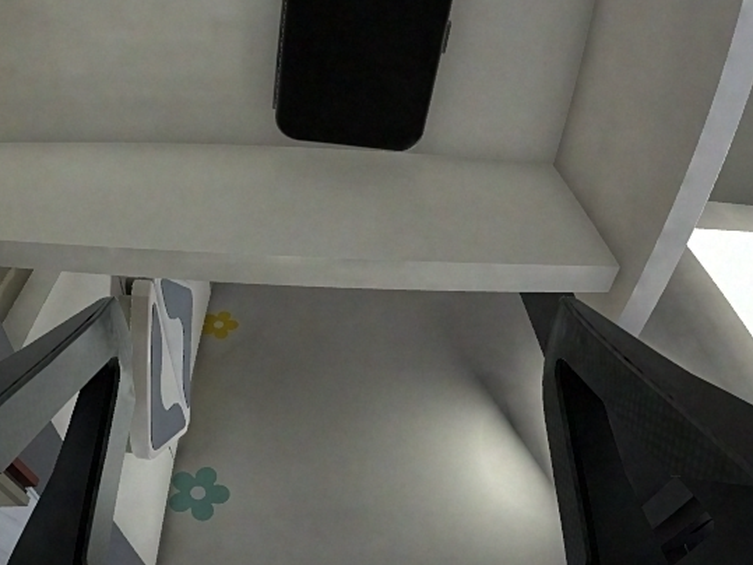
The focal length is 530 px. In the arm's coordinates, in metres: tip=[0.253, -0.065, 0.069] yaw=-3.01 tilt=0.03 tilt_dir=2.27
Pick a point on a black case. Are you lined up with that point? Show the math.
Black case: pixel (340, 86)
Where the gripper would land: (330, 82)
Offset right in the image ~ 0.004 m
Offset up in the image ~ -0.003 m
Image right, in the arm's axes = (cos(yaw), sin(yaw)) = (cos(-3.01), sin(-3.01)) = (-0.991, -0.131)
Image up, in the arm's axes = (-sin(yaw), cos(yaw)) = (0.131, -0.991)
Move = offset right * image right + offset up * image up = 0.004 * (-0.991, -0.131) + (-0.003) * (0.131, -0.991) = (-0.004, 0.002) m
New position = tip + move = (0.253, -0.065) + (-0.004, 0.002) = (0.249, -0.063) m
Distance to move = sqrt((-0.004)**2 + 0.002**2) = 0.004 m
Lined up (within 0.02 m)? 0.004 < 0.02, so yes
